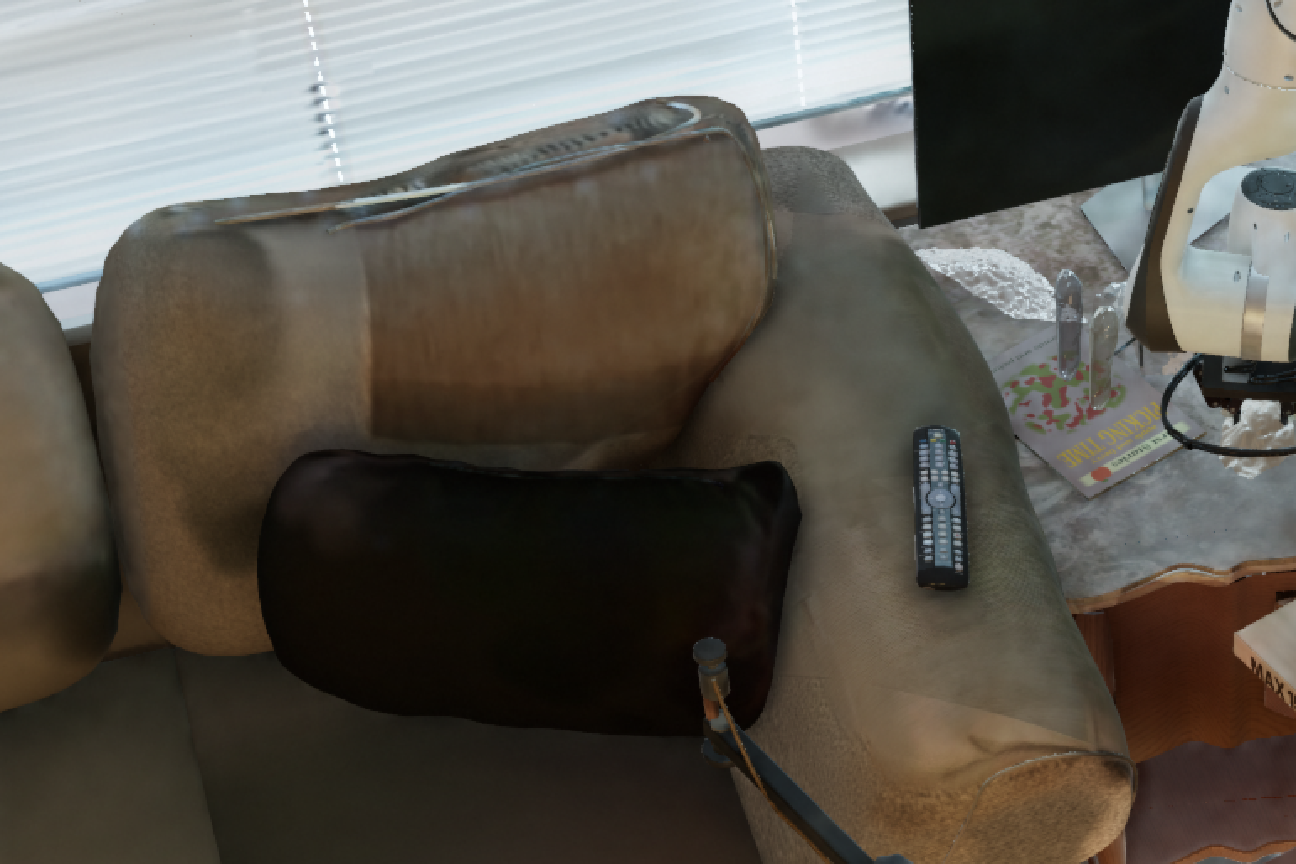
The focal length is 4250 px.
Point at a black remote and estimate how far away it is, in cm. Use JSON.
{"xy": [930, 511], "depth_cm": 401.8}
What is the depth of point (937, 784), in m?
3.855
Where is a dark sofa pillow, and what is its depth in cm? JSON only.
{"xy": [560, 648], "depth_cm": 403.8}
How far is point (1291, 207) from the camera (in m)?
3.957
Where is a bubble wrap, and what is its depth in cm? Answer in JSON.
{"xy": [997, 281], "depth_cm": 449.2}
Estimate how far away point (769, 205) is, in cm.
427.4
